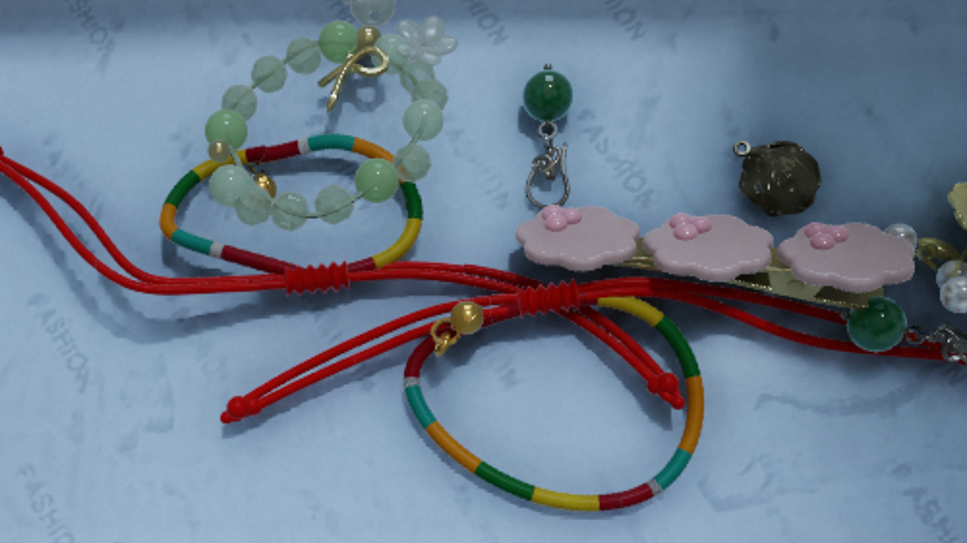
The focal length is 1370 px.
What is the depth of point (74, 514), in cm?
26.1
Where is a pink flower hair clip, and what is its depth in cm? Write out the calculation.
Position in the image: (687, 242)
Endpoints: (522, 245), (914, 269)
Apparent size = √((914 - 522)² + (269 - 245)²) = 393 px
True size ≈ 6.7 cm
Depth = focal length × true size / apparent size = 1370 × 6.7 / 393 = 23.4 cm
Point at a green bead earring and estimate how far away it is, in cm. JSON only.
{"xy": [880, 337], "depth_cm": 24.1}
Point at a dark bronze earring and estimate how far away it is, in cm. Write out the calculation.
Position in the image: (801, 190)
Endpoints: (741, 178), (821, 178)
Apparent size = 821 - 741 = 80 px
True size ≈ 1.5 cm
Depth = focal length × true size / apparent size = 1370 × 1.5 / 80 = 25.7 cm
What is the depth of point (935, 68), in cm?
26.5
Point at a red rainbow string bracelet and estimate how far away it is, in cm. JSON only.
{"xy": [294, 273], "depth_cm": 25.9}
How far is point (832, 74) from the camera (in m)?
0.267
